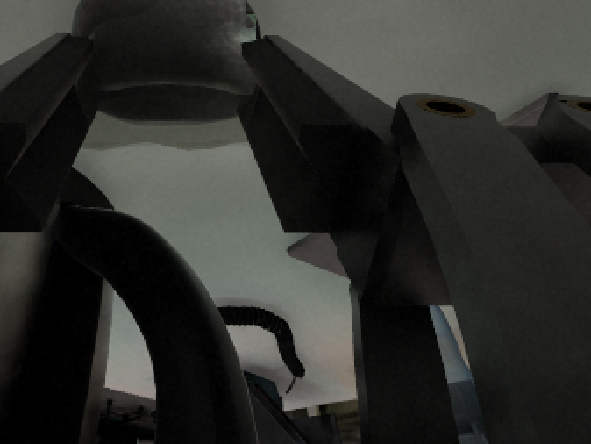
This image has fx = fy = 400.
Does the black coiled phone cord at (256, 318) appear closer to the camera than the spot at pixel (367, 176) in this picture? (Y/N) N.
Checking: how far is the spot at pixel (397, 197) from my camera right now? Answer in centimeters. 5.3
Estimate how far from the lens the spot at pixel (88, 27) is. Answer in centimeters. 8.7
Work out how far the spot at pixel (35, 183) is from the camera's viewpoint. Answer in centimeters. 5.7
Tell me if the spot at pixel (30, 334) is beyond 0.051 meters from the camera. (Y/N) Y.
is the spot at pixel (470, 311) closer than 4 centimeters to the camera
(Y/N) Y.
